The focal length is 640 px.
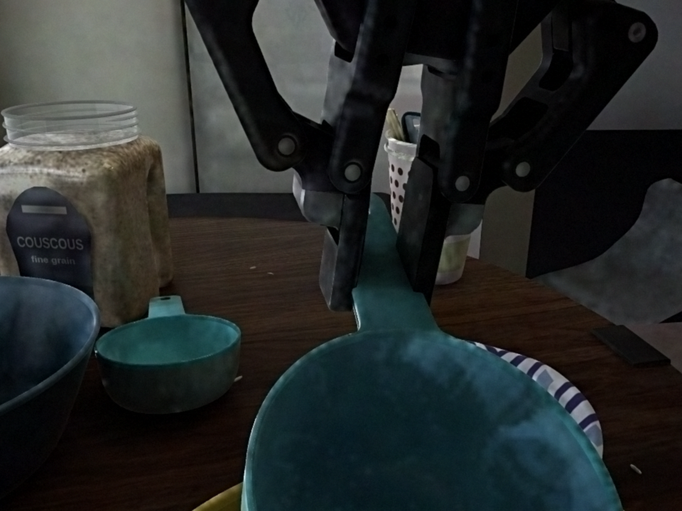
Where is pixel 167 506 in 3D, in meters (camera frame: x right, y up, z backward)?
(-0.081, -0.117, -0.298)

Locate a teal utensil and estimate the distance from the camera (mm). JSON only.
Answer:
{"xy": [131, 358], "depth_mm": 397}

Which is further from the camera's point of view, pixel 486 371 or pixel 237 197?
pixel 237 197

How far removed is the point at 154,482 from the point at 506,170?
23.4cm

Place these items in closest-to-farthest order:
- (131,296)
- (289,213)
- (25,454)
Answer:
1. (25,454)
2. (131,296)
3. (289,213)

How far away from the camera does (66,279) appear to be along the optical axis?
45.2 cm

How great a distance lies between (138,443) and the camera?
1.120 feet

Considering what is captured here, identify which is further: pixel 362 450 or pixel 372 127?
pixel 362 450

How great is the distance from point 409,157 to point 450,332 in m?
0.137

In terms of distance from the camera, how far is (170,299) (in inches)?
18.29

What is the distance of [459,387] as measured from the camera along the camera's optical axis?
0.190 meters

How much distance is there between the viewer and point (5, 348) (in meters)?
0.380

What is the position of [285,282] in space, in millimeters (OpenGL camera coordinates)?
(-48, -23, -545)

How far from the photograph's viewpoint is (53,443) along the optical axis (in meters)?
0.312

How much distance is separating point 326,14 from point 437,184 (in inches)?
2.19

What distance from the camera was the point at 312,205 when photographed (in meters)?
0.179

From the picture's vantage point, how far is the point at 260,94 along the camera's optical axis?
6.26 inches

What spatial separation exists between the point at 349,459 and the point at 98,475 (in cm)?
17.6
